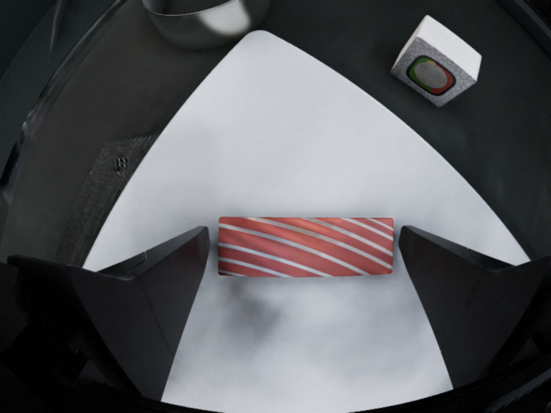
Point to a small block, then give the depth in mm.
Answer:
(432, 60), 94 mm

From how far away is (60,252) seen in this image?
12.4 centimetres

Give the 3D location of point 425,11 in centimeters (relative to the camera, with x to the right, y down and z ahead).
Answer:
(10.8, -14.0, 12.5)

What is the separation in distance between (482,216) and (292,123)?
11.9cm

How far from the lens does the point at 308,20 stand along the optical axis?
126 mm

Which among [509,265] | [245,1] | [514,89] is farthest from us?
[514,89]

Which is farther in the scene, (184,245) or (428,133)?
(428,133)

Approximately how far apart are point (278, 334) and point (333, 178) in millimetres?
79

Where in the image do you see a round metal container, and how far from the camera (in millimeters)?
(217, 19), 103 millimeters

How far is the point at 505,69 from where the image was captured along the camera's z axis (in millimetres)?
123

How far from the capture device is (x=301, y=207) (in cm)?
11.6

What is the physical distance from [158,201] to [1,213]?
17.3cm

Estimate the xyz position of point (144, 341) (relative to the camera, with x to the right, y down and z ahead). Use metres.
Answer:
(-0.037, 0.038, 0.059)

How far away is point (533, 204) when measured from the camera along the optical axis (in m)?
0.118

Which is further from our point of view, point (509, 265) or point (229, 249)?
point (229, 249)

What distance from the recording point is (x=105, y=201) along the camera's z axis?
0.409 ft

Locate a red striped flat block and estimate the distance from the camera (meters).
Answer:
(239,241), 0.104 meters

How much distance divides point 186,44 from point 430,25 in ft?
0.427

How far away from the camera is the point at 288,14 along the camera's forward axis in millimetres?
127

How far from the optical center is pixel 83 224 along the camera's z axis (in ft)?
0.409
